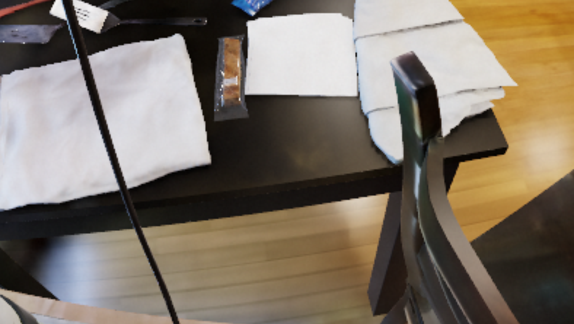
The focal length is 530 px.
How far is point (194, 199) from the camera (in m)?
0.659
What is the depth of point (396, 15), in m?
0.863
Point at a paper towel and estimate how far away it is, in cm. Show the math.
Pixel: (322, 69)
Edge pixels: (248, 54), (355, 54)
Apparent size = 355 - 248 = 107 px
True size ≈ 16.7 cm
Depth = focal length × true size / apparent size = 530 × 16.7 / 107 = 82.7 cm
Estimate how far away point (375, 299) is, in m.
1.226
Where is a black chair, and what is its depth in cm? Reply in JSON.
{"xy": [478, 321], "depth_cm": 37.4}
